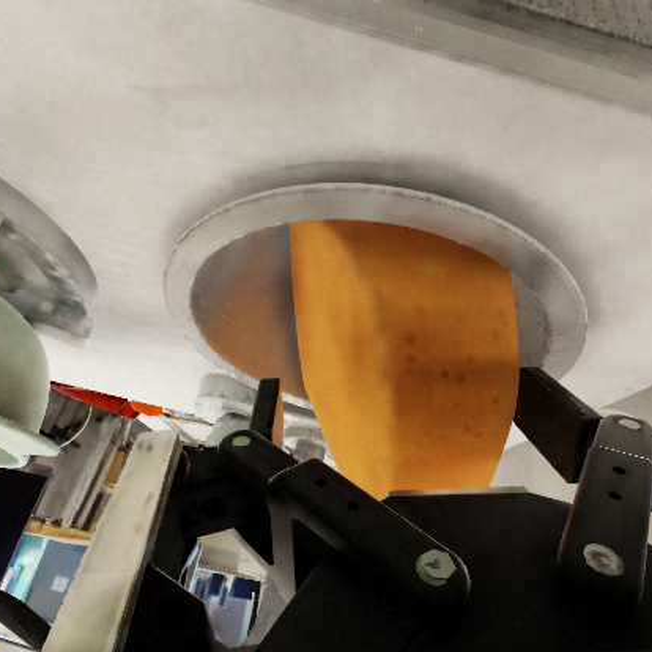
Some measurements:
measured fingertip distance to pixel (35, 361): 5.3 inches.
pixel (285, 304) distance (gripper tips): 3.8 inches.
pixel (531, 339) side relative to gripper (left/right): Right.
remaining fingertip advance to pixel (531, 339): 0.7 inches.
